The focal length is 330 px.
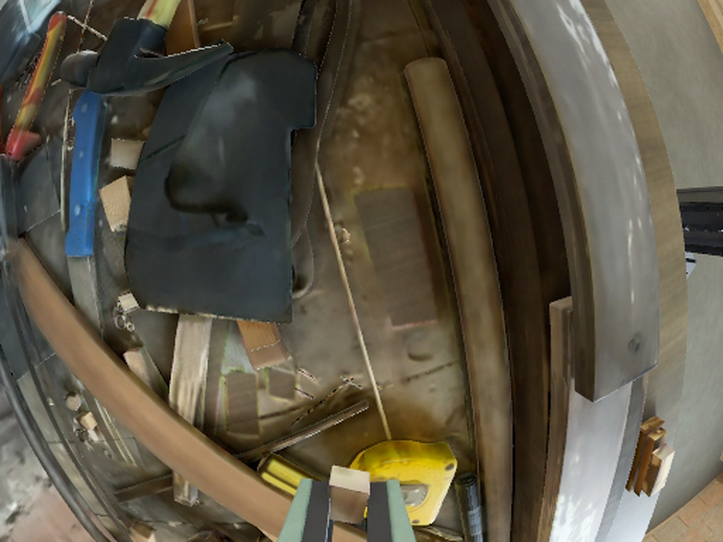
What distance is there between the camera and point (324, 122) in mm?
157

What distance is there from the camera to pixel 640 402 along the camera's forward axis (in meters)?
0.14

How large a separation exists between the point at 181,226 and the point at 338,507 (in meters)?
0.15

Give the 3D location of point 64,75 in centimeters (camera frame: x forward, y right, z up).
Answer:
(12.3, -18.8, 12.4)

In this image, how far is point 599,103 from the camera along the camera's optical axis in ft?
0.29

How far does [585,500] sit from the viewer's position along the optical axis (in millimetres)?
124

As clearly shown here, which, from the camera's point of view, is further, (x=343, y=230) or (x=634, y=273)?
(x=343, y=230)

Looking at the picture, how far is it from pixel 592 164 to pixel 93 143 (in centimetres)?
25.8

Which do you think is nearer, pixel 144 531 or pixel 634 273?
pixel 634 273

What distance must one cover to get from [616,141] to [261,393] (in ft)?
0.70

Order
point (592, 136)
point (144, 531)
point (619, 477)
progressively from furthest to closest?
point (144, 531)
point (619, 477)
point (592, 136)

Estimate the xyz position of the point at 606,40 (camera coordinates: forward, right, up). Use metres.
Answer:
(0.150, 0.175, 0.165)

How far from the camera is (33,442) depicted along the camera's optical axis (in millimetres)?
177

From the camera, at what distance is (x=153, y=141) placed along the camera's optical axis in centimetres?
14.6

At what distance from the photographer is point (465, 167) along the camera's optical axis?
0.14 m

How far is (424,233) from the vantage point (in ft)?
0.55

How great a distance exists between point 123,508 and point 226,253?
0.942ft

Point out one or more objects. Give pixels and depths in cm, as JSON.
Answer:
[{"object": "blue handled knife", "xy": [85, 170], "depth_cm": 15.2}, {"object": "wide brown slat", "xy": [266, 503], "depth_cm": 16.9}, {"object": "black marker", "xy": [462, 486], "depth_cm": 17.7}, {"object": "dark grey slab", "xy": [243, 105], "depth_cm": 14.4}, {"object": "small wooden block", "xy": [350, 498], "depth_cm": 10.0}, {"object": "round wooden dowel", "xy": [470, 243], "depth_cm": 15.0}]
